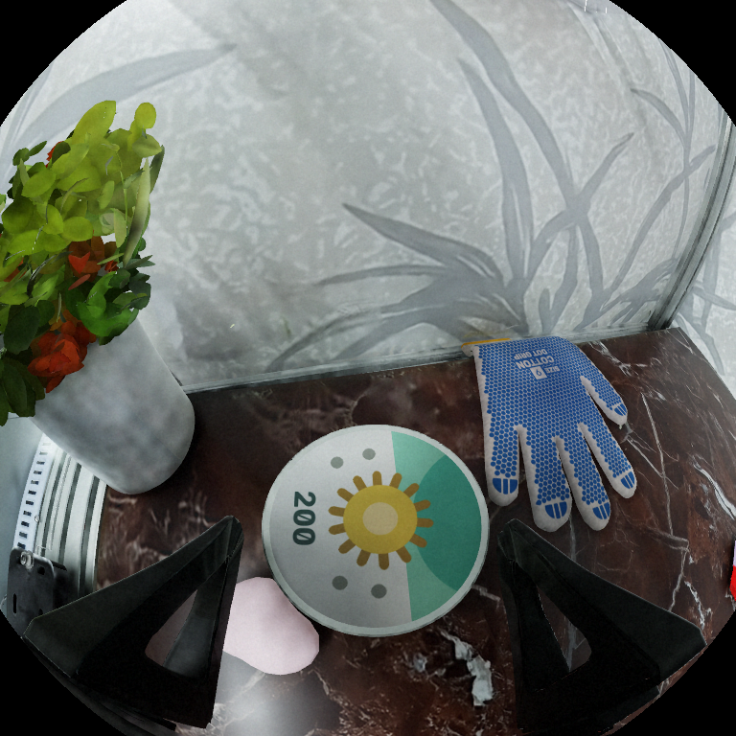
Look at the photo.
Is the camera more than 4 in away from the spot at (560, 396)?
yes
Please compute the straight-line distance between the spot at (612, 561) and the potted plant at (103, 382).
Around 12.2 in.
What's the z-distance of the potted plant at (103, 382) from the camera?
Close to 4.3 in.
Which is the more distant of the spot at (568, 555) and the spot at (285, 520)?
The spot at (568, 555), by depth.
